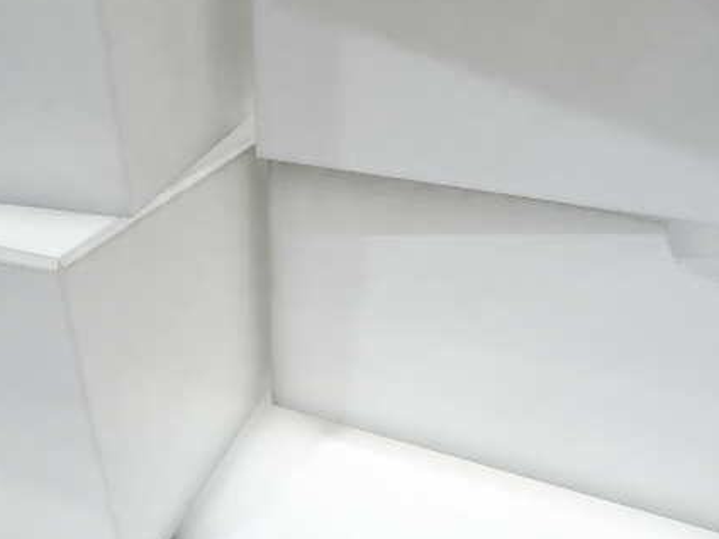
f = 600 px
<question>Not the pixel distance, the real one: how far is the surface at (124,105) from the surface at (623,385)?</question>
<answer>96 millimetres</answer>
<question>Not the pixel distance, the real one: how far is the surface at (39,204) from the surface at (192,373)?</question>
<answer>41 millimetres</answer>
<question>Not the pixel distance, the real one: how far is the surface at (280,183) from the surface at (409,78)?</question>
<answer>36 millimetres</answer>
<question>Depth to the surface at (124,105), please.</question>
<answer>76 millimetres</answer>
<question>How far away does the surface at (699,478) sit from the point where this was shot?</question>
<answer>115 millimetres</answer>
